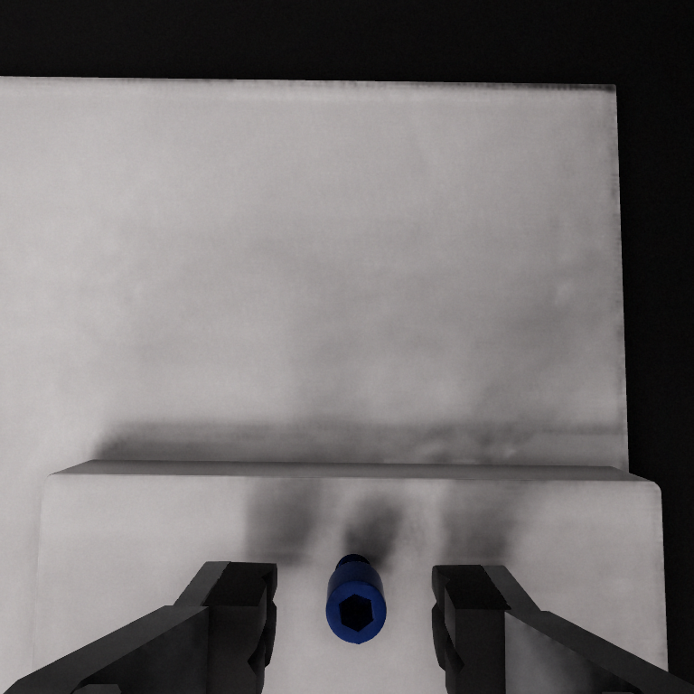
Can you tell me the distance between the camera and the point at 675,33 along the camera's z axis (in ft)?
0.385

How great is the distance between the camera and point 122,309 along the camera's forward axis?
105 mm

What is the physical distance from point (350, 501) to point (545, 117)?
123 millimetres

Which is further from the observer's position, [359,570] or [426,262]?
[426,262]

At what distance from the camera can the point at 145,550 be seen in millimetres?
88

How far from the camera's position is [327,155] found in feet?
0.354

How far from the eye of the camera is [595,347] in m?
0.105

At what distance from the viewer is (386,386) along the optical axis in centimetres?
10.4

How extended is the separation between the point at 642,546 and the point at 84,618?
0.442 feet

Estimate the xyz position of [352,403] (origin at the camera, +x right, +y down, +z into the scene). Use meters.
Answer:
(0.002, 0.016, 0.104)

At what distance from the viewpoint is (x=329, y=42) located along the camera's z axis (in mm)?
117

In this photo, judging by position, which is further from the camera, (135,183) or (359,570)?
(135,183)

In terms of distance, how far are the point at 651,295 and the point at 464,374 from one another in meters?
0.065

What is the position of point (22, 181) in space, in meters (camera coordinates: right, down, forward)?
(-0.096, -0.049, 0.107)

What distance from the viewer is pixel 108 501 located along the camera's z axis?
8.9 centimetres

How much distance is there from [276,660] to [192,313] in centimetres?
9.0

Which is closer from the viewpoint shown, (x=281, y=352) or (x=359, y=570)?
(x=359, y=570)
